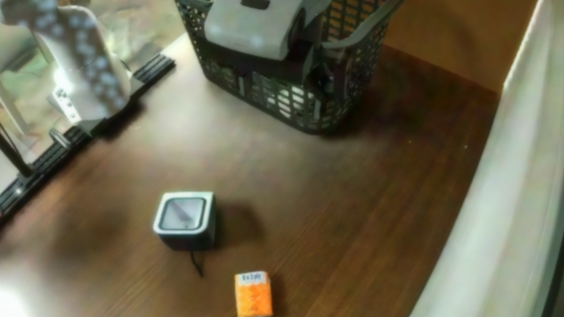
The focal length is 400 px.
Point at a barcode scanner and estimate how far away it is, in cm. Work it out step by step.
Location: (173, 222)
Edge pixels: (154, 231), (214, 235)
Apparent span = √((214 - 154)² + (235 - 231)²) = 60 px
Real span ≈ 10.0 cm
Depth = focal length · real span / apparent span = 400 · 10.0 / 60 = 66.7 cm
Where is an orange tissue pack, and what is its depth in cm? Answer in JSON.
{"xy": [247, 297], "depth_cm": 59.5}
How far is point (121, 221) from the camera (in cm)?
73.4
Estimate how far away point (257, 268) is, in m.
0.651
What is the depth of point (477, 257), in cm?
34.1
